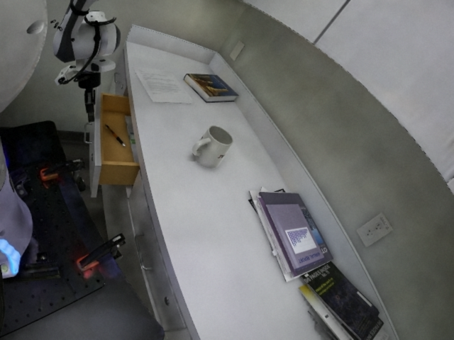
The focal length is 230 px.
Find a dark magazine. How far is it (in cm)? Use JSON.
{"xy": [345, 292], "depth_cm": 59.2}
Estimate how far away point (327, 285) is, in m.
0.602
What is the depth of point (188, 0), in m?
1.023
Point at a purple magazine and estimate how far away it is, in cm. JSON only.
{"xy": [298, 235], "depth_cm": 69.3}
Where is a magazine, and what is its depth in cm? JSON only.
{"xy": [276, 242], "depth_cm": 63.2}
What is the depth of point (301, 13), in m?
0.515
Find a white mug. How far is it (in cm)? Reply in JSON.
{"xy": [211, 142], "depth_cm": 66.5}
